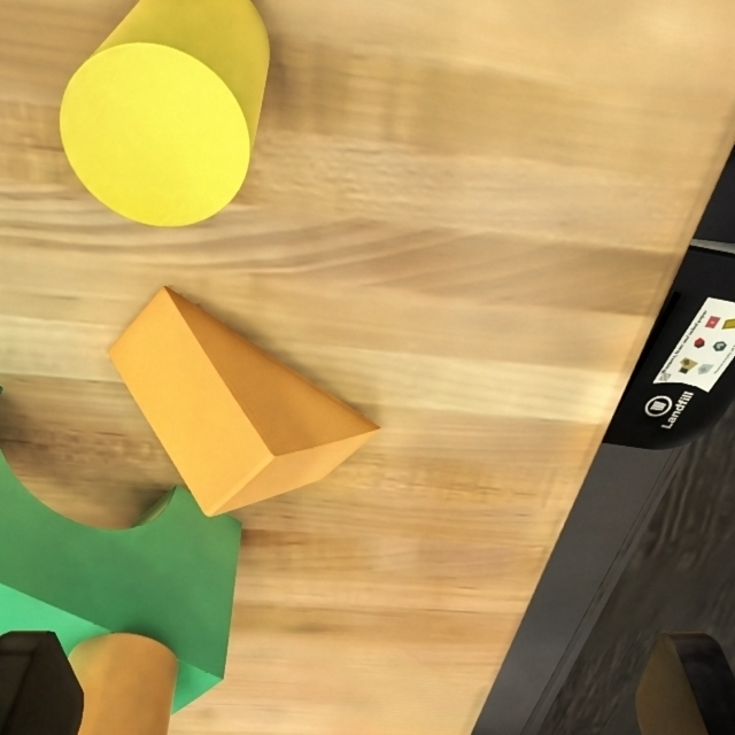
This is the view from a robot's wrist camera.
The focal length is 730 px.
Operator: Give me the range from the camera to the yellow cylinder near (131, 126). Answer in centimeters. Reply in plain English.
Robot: The depth is 14.7cm.
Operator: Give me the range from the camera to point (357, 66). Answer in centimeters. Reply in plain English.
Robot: The depth is 21.4cm.
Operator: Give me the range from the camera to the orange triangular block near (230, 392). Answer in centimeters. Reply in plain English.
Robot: The depth is 24.2cm.
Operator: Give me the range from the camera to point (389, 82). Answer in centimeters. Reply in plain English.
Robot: The depth is 21.7cm.
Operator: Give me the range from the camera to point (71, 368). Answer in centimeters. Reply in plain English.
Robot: The depth is 27.5cm.
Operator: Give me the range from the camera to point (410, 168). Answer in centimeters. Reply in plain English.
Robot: The depth is 23.3cm.
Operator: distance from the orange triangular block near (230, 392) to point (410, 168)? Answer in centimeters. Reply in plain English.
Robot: 9.3cm
